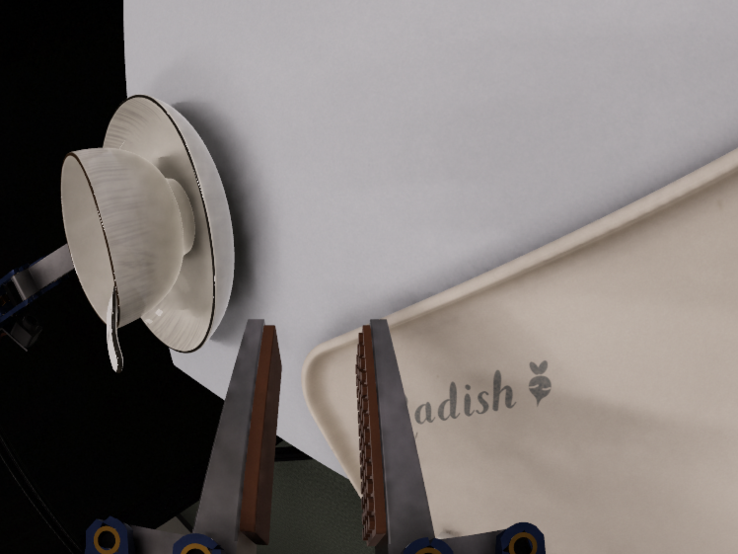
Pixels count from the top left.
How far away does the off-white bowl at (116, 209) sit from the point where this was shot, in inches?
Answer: 6.2 inches
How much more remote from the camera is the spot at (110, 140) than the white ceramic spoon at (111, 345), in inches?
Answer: 2.8 inches
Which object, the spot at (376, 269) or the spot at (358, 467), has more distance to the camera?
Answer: the spot at (358, 467)
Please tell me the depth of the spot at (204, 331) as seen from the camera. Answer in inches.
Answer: 9.2 inches
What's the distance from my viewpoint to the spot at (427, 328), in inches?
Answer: 6.2 inches
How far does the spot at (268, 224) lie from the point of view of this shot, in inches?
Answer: 7.9 inches
